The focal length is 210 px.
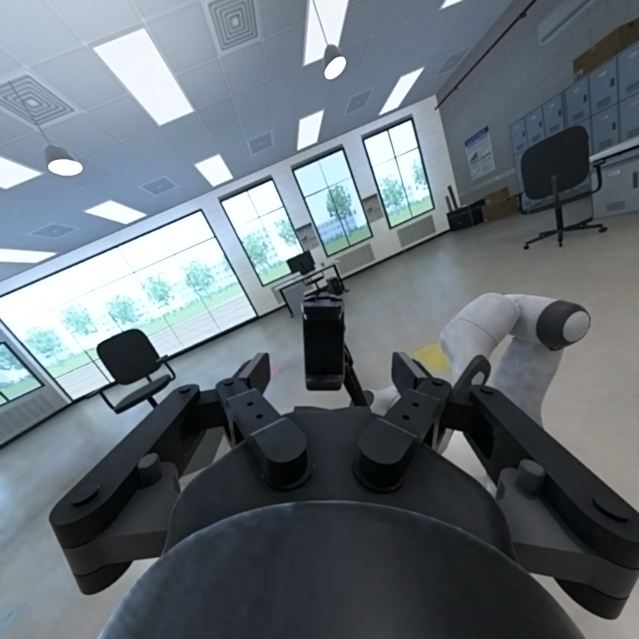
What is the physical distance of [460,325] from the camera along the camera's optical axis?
509mm

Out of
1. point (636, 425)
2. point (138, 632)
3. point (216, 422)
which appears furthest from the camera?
point (636, 425)

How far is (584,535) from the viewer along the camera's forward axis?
0.048 m

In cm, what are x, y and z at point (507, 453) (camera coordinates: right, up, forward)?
(6.3, -4.5, 7.2)

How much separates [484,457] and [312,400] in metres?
1.706

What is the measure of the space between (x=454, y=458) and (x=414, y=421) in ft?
3.721

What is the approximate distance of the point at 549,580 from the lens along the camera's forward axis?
0.553m

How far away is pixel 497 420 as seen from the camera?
7.7 cm

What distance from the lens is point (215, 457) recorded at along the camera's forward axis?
154.0 cm

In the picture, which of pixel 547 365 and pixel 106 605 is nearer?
pixel 547 365

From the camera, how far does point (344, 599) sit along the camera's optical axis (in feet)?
0.064

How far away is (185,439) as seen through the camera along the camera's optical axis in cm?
9.6

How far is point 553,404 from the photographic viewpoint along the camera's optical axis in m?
0.931

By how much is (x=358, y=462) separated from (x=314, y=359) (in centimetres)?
14.1

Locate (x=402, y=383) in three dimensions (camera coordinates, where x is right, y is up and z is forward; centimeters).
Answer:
(4.9, -3.8, 12.7)

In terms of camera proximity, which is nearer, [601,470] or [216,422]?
[216,422]

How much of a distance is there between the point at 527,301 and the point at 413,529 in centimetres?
69.4
